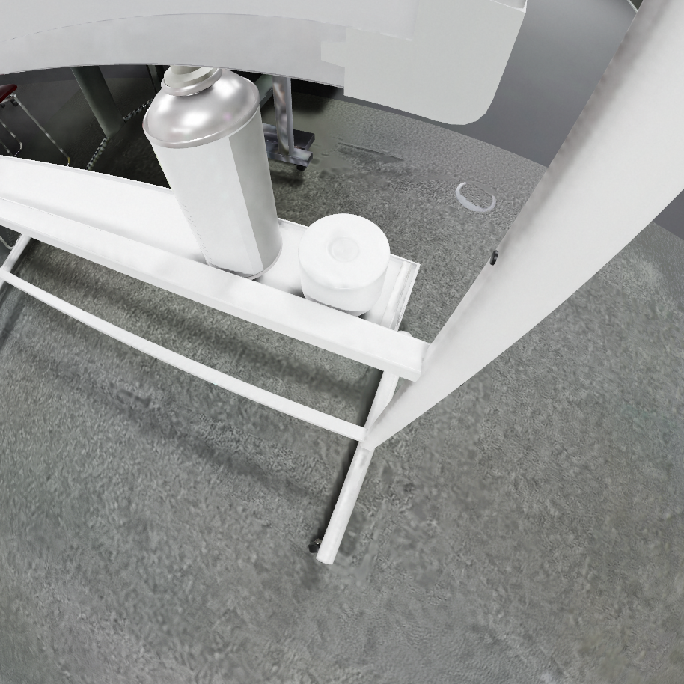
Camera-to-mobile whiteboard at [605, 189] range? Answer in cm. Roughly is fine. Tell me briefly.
Roughly 7 cm from the viewpoint.
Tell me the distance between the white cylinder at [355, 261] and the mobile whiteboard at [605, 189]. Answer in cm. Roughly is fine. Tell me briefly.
Around 19 cm, point to point.
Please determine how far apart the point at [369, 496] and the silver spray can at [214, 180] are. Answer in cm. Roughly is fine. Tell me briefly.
Estimated: 81 cm.
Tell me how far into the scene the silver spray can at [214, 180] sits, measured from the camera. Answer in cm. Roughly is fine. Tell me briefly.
Estimated at 19 cm.
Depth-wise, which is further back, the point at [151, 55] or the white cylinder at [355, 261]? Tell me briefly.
The white cylinder at [355, 261] sits farther back.
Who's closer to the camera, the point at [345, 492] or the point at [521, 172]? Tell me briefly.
It's the point at [345, 492].
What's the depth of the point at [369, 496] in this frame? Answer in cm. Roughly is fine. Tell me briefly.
86 cm, roughly.
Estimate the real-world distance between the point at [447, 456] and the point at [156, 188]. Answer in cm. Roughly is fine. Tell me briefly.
83 cm or so.
